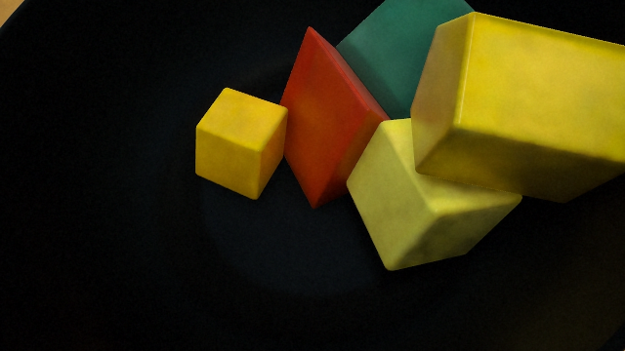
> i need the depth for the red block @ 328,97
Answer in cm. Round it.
About 13 cm from the camera.
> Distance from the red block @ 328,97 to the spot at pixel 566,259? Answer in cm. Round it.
Roughly 8 cm in a straight line.
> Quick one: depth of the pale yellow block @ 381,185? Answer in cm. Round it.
Roughly 12 cm from the viewpoint.
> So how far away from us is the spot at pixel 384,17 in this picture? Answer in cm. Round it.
14 cm.
